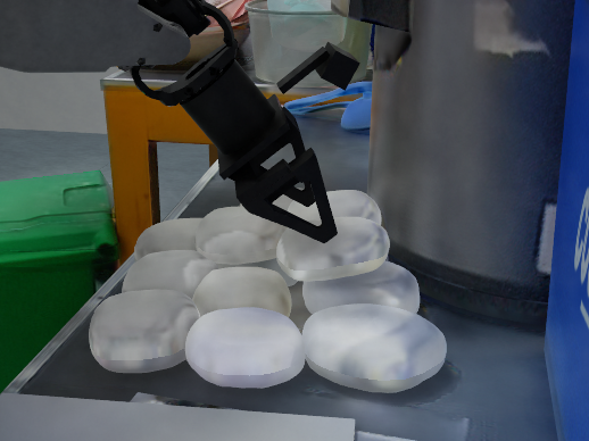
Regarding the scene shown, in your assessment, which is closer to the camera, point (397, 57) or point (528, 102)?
point (528, 102)

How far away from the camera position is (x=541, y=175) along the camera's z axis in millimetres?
661

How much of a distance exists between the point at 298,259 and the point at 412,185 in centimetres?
13.4

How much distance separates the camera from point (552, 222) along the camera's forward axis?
671 mm

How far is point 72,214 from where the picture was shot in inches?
63.54

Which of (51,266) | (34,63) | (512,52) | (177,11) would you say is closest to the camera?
(34,63)

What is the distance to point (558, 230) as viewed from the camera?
0.59 metres

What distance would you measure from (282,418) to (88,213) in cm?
113.8

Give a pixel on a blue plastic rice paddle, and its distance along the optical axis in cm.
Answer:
[354, 114], 127.8 cm

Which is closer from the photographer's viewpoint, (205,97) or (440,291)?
(205,97)

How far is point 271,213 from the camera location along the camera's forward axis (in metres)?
0.63

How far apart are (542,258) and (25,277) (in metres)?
1.17

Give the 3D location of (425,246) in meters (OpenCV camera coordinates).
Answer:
(0.120, 0.023, 0.743)

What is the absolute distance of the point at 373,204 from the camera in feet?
2.60

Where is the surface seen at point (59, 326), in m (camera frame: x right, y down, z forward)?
(-0.484, 0.219, 1.660)

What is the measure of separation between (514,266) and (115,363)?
341 millimetres

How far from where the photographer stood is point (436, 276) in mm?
742

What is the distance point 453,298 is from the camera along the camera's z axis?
2.408 feet

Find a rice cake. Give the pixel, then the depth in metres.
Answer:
(363, 352), 0.601 metres
